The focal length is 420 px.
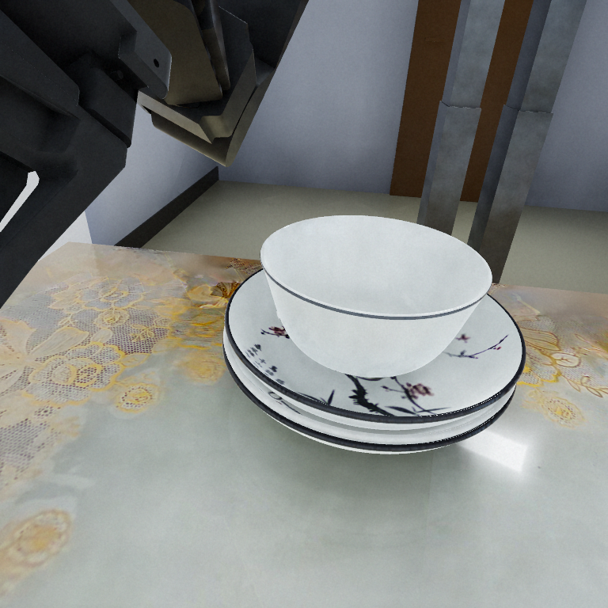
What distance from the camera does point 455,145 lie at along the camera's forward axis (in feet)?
1.985

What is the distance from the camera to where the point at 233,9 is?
43.1 cm

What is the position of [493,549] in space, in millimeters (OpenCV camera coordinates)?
(87, 113, 196)

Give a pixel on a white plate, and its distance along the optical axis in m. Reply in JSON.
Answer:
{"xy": [305, 430], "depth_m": 0.205}

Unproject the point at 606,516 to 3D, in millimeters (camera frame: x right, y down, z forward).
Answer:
(151, 106, 212)

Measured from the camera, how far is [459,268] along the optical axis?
26.6cm

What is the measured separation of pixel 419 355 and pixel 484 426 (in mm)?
46

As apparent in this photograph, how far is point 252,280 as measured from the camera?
29.9 centimetres

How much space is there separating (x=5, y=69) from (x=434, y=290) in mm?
246

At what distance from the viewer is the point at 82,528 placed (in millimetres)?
196

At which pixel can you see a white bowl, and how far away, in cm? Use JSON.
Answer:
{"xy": [413, 309], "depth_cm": 29.4}

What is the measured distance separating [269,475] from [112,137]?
0.174 metres

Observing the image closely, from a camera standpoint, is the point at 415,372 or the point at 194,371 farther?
the point at 194,371

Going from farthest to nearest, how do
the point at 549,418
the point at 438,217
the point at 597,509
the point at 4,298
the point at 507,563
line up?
the point at 438,217
the point at 549,418
the point at 597,509
the point at 507,563
the point at 4,298

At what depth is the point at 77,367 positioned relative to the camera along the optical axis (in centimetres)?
28.9

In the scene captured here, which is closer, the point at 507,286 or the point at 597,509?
the point at 597,509

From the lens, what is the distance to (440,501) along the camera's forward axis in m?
0.215

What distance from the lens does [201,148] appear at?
44.8cm

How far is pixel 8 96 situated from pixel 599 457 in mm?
315
